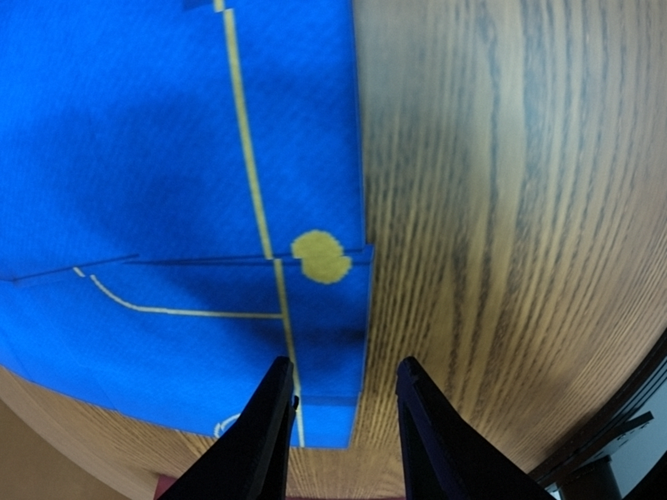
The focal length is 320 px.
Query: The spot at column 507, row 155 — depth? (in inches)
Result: 3.4 inches
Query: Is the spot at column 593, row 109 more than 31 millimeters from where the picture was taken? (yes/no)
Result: yes
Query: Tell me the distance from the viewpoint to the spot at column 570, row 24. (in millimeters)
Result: 62 millimeters
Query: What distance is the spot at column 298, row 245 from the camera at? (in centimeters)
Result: 10.0 centimeters
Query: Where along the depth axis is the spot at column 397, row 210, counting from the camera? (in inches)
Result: 3.9 inches
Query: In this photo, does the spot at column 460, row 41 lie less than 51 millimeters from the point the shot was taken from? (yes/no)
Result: no
